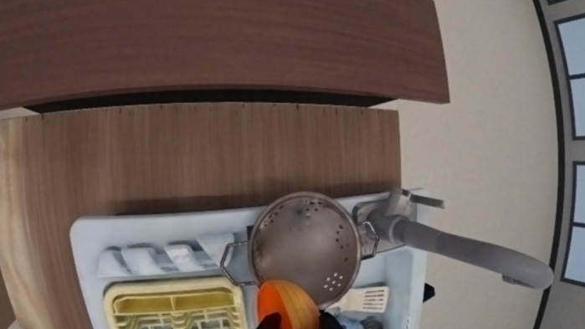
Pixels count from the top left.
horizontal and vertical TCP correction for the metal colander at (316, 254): Right by 16mm and up by 19mm
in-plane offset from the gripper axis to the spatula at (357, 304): Right by 79mm and down by 89mm
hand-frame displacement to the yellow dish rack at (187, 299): Left by 108mm, down by 25mm and forward by 74mm
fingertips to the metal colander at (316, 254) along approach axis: 98mm
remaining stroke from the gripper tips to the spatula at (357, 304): 190mm
